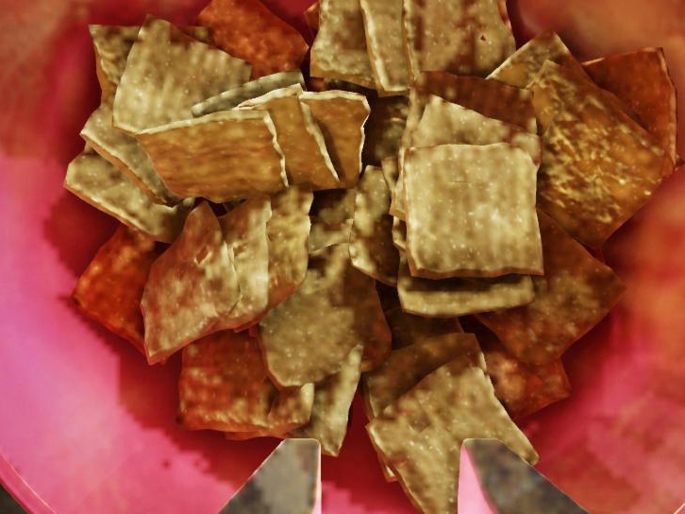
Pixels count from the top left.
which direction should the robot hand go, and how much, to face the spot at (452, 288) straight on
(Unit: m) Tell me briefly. Correction is 0.011 metres to the right and 0.009 metres up.
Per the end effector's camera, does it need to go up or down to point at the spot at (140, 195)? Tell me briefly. Up, as the camera sees it.
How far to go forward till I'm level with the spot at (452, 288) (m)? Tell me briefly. Approximately 0.035 metres.
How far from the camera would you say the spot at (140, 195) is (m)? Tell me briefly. I'd estimate 0.136 metres.
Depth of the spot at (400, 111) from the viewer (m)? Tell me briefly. Depth: 0.139 metres.
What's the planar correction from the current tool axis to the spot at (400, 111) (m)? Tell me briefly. Move the gripper 0.004 metres to the right and 0.031 metres up.
